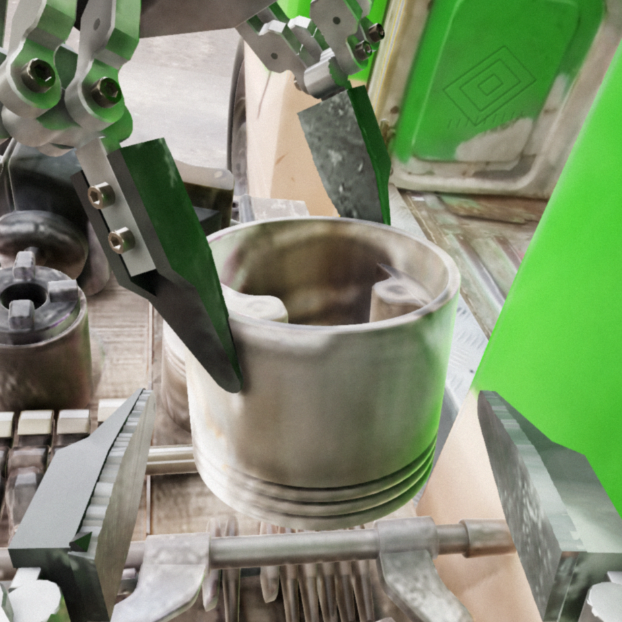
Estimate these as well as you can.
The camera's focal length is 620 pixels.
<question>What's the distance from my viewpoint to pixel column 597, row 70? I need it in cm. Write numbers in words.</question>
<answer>eighty-three centimetres</answer>
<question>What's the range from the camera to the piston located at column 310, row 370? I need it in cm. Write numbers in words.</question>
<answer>fourteen centimetres</answer>
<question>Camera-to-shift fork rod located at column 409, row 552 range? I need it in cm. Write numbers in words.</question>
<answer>twenty-eight centimetres</answer>
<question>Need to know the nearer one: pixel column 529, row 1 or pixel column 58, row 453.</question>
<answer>pixel column 58, row 453</answer>
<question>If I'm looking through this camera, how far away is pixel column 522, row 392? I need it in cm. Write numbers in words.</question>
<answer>thirty centimetres</answer>
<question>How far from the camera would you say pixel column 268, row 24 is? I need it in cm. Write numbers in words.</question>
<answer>nineteen centimetres</answer>
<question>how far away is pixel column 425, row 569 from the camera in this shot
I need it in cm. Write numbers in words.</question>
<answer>twenty-eight centimetres</answer>
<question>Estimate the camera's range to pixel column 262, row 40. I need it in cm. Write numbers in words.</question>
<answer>twenty centimetres</answer>
